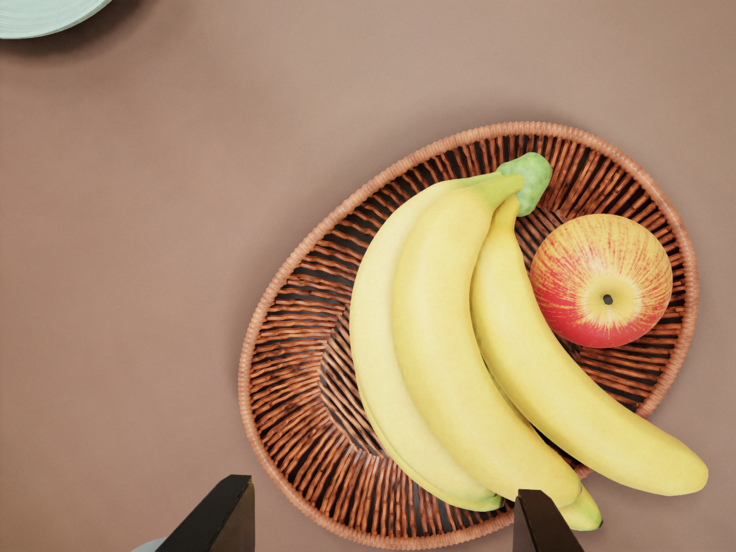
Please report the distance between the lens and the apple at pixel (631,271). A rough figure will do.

32 centimeters

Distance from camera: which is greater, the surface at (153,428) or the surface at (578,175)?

the surface at (153,428)

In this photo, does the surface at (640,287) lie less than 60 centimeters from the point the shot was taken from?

yes

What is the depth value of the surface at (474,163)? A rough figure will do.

37 centimeters

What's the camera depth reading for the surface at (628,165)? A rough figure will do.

35 centimeters

